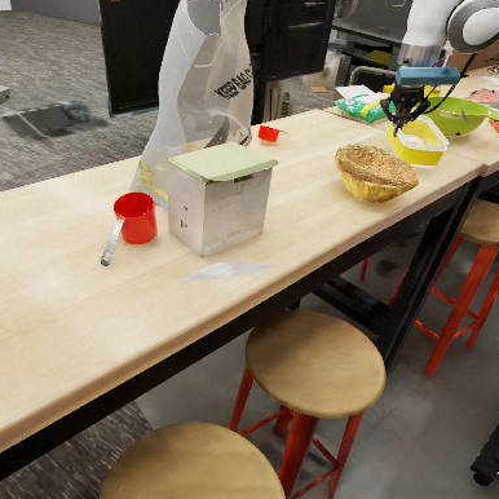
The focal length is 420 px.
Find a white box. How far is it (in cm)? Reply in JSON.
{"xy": [219, 212], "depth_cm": 75.0}
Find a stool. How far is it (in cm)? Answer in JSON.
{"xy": [163, 493], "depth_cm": 77.6}
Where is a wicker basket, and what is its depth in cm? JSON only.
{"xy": [356, 185], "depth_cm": 95.5}
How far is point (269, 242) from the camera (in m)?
0.842
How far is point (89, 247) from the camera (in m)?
0.804
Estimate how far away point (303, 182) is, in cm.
105.8
